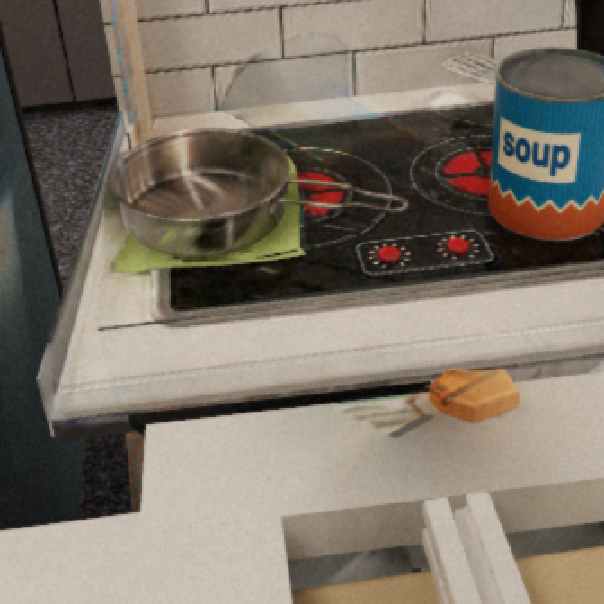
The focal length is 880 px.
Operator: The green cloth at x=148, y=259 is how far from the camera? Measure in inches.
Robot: 18.6 inches
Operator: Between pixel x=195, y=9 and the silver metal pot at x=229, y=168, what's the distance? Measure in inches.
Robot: 4.8 inches
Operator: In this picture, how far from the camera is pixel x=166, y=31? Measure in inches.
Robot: 22.7 inches
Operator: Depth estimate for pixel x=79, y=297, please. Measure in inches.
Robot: 17.2 inches
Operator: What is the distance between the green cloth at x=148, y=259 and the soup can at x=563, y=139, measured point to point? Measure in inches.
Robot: 8.7 inches
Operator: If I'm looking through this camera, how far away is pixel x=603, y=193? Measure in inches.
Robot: 18.2 inches
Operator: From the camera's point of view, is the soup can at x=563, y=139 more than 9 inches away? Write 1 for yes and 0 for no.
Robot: 1
